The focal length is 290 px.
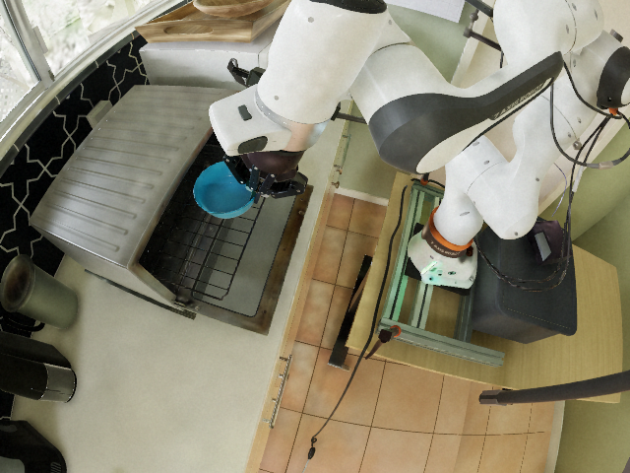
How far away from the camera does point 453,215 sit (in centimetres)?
57.4

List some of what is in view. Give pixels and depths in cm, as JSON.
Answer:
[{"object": "grey-green container", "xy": [50, 296], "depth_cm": 44.3}]

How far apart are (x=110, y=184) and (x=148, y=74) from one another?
45.3cm

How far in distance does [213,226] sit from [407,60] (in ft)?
1.619

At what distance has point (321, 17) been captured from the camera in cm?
17.5

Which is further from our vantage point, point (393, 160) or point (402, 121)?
point (393, 160)

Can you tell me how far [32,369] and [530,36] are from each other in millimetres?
921

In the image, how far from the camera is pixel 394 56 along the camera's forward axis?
230mm

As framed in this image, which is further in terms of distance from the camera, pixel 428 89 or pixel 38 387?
pixel 38 387

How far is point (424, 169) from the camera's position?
0.258m

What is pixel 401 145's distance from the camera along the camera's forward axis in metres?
0.235

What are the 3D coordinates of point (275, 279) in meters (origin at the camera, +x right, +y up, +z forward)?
(-0.076, -0.081, 0.547)

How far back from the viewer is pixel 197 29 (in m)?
0.604

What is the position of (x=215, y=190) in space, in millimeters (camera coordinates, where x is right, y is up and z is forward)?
(-182, 83, 505)

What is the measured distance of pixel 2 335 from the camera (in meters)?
0.314

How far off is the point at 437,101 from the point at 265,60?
48.3cm

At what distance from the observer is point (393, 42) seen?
23.1 cm

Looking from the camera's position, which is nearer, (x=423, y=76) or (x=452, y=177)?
(x=423, y=76)
